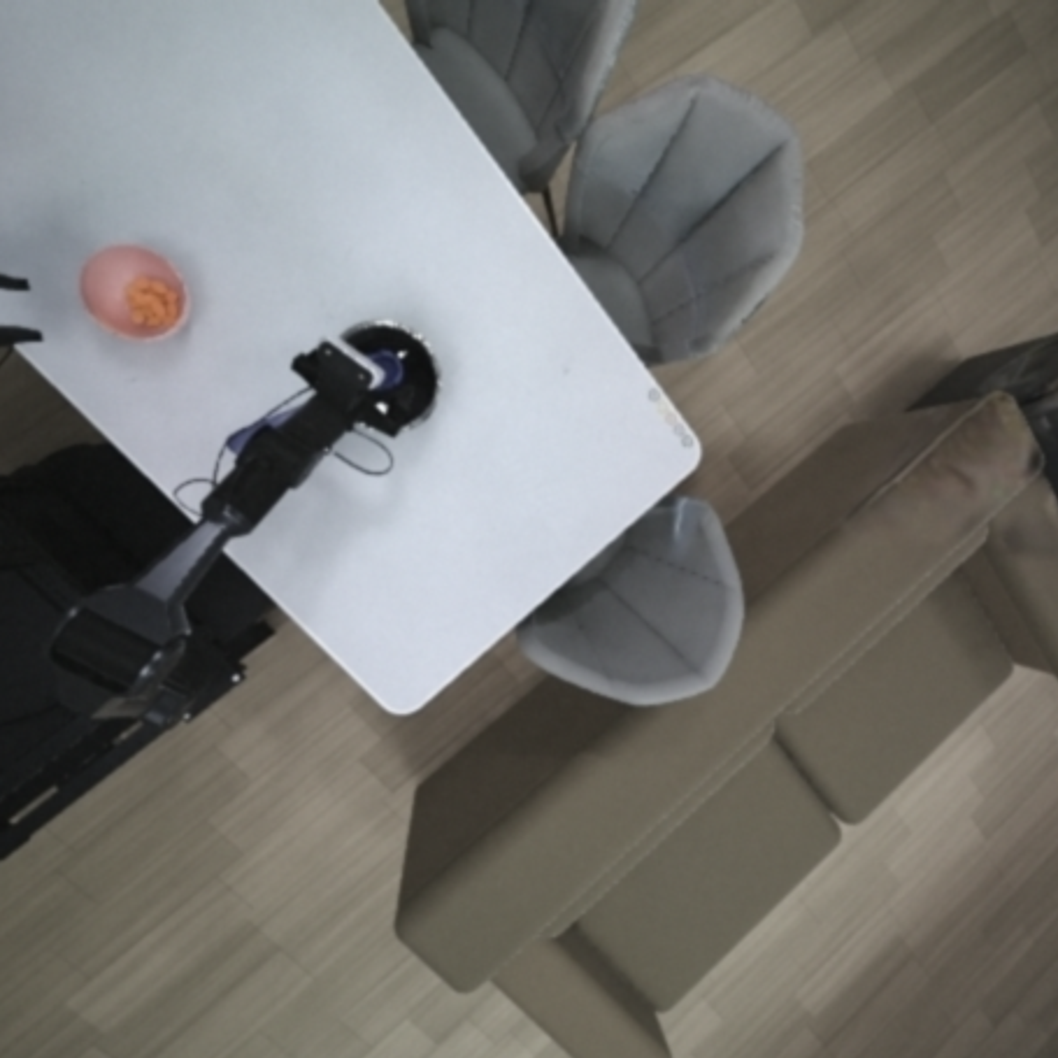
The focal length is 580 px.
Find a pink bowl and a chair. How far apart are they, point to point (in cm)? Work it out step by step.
Pink bowl: pixel (98, 268), depth ≈ 83.5 cm
Chair: pixel (635, 229), depth ≈ 124.2 cm
Difference across the image ≈ 83.6 cm
Depth difference = 124.2 - 83.5 = 40.7 cm
Total distance = √(difference across the image² + depth difference²) = √(83.6² + 40.7²) = 93.0 cm
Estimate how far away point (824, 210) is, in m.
1.96
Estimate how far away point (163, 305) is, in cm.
89.0
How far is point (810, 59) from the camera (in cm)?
190.0
